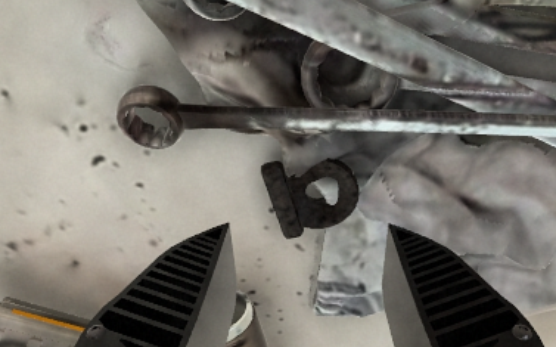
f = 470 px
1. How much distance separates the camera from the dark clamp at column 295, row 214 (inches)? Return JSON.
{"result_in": 7.1}
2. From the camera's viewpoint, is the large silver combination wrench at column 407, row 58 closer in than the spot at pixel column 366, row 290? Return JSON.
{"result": true}
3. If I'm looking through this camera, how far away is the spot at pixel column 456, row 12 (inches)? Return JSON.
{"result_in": 5.4}
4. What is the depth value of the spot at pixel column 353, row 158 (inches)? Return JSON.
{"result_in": 6.8}
